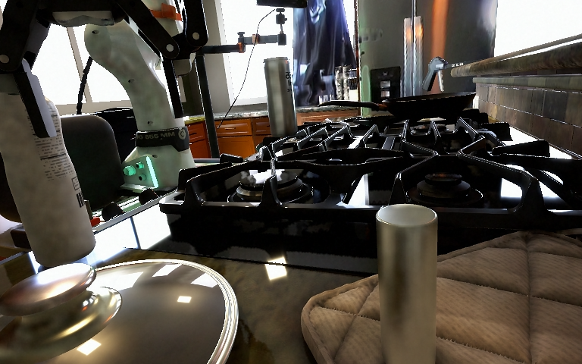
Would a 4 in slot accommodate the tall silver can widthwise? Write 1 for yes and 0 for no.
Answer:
1
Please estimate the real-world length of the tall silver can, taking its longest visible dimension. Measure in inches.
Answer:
6.0 in
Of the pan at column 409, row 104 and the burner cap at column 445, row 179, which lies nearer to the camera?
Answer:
the burner cap
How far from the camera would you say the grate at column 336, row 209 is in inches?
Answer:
12.0 in
